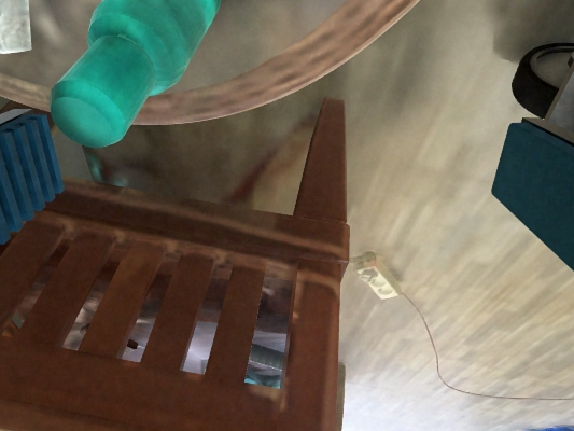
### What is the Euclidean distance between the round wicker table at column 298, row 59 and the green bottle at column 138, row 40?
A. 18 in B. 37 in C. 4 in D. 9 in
C

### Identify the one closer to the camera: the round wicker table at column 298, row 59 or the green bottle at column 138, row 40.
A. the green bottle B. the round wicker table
A

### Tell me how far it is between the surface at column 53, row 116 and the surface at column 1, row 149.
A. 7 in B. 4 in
B

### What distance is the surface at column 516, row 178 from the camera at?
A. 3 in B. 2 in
A

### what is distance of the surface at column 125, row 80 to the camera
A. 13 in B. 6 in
B

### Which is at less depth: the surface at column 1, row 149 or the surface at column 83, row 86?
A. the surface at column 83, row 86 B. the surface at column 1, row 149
B

